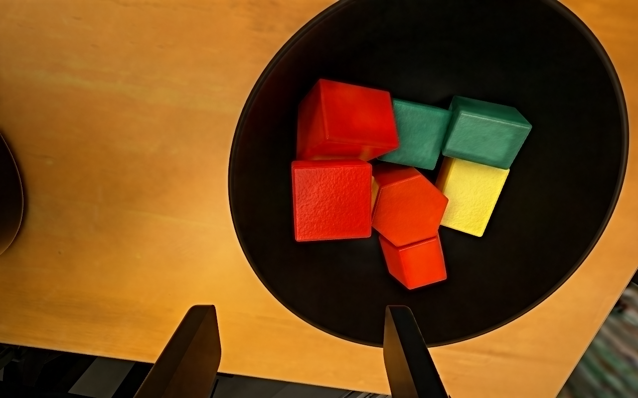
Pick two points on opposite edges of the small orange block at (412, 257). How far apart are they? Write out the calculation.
Physical size ≈ 3.5 cm
Endpoints: (386, 263), (442, 251)
Size in the image = sqrt((442 - 386)^2 + (263 - 251)^2) = 57 px
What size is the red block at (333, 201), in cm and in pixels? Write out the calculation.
Physical size ≈ 3.8 cm
Endpoints: (331, 159), (335, 239)
Size in the image = sqrt((335 - 331)^2 + (239 - 159)^2) = 80 px
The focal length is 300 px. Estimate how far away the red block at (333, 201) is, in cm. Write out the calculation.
Distance = focal length * physical size / size in the image = 300 * 3.8 / 80 = 14.2 cm
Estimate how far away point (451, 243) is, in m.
0.198
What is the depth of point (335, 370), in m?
0.259
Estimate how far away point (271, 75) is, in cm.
11.9
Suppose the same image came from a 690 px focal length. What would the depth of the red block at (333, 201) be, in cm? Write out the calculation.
Distance = focal length * physical size / size in the image = 690 * 3.8 / 80 = 32.8 cm
